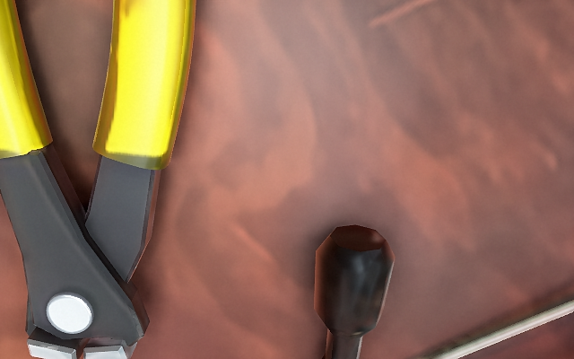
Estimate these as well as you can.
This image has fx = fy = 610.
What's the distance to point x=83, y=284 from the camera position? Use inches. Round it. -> It's about 5 inches away.
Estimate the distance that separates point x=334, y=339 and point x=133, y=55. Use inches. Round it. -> My estimate is 3 inches.
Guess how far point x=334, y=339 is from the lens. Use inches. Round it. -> 6 inches from the camera.
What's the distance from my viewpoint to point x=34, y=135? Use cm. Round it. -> Roughly 12 centimeters.
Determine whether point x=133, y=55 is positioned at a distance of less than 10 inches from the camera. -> Yep
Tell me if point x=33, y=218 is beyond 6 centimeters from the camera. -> Yep
